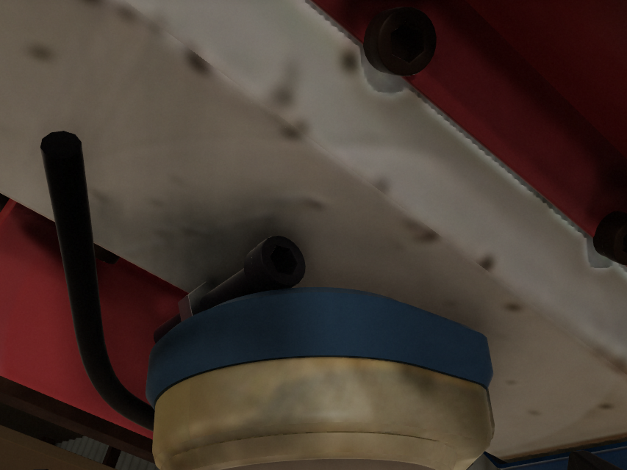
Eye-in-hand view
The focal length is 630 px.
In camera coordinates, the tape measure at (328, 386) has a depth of 98 mm.
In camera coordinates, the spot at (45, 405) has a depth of 908 mm.
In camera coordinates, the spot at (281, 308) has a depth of 105 mm.
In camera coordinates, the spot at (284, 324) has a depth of 103 mm.
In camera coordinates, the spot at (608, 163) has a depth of 114 mm.
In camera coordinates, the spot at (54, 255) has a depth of 154 mm.
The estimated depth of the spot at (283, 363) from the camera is 100 mm.
